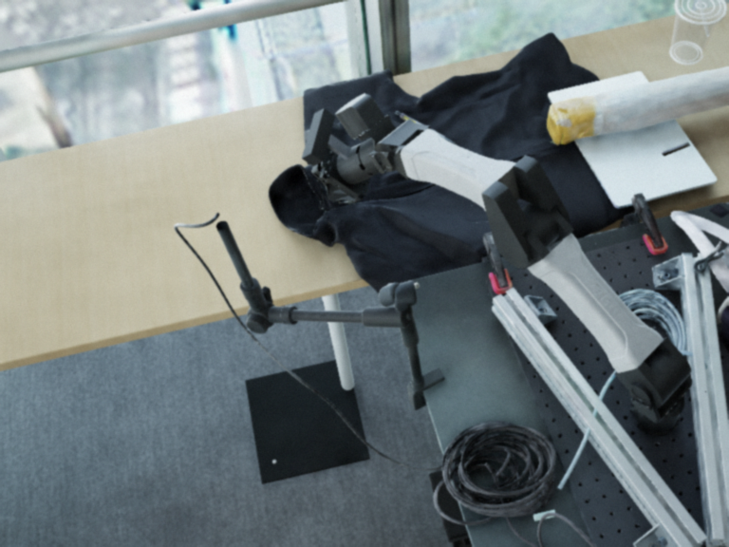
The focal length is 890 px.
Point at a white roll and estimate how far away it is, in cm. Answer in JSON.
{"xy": [598, 108], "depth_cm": 160.0}
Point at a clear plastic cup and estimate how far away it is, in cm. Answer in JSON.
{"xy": [699, 36], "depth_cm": 169.1}
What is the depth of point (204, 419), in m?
2.19
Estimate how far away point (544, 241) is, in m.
1.22
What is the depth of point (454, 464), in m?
1.30
